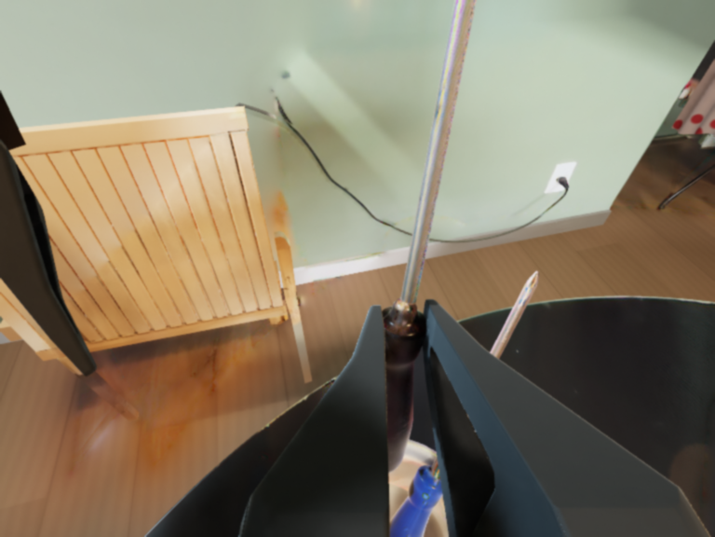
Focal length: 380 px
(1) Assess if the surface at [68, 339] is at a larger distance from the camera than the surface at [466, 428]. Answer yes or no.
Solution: yes
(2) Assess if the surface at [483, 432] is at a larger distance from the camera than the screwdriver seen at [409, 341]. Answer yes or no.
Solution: no
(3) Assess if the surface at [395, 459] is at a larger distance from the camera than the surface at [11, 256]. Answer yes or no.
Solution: yes
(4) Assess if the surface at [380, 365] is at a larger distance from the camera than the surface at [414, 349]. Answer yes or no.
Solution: no
